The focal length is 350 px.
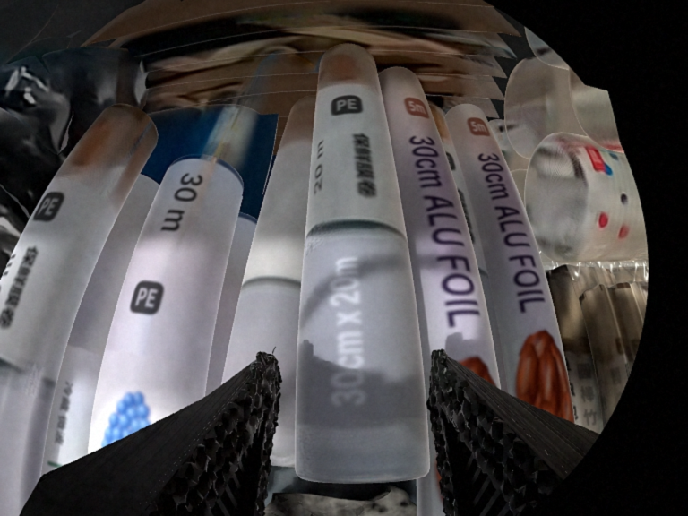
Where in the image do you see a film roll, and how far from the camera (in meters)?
[134,361], 0.130 meters

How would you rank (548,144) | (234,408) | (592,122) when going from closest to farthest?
(234,408) < (592,122) < (548,144)

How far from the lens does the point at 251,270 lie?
0.559ft

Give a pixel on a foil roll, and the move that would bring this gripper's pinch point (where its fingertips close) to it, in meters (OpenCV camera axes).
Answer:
[493,184], offset (0.086, -0.078, 0.088)

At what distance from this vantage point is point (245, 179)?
231 millimetres

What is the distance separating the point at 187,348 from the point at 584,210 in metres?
0.20

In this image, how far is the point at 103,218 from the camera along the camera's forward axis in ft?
0.50

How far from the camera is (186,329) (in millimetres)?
151

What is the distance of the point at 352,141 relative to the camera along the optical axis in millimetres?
153

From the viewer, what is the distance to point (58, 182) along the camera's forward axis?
136 millimetres

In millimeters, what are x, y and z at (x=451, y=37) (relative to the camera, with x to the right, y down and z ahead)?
(82, -167, 218)

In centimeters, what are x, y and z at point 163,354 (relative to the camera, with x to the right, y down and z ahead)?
(-8.1, 4.3, 13.8)

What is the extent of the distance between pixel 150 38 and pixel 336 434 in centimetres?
29.8

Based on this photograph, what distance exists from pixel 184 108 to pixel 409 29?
0.19 metres

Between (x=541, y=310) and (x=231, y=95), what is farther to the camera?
(x=231, y=95)

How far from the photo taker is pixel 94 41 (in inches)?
7.74

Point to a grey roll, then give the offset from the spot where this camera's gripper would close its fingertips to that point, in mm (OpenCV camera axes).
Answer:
(348, 218), offset (-2, -50, 25)

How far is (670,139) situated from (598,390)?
7.84 inches

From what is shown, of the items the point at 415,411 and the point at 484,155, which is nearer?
the point at 415,411

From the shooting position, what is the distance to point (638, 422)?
1.1 centimetres
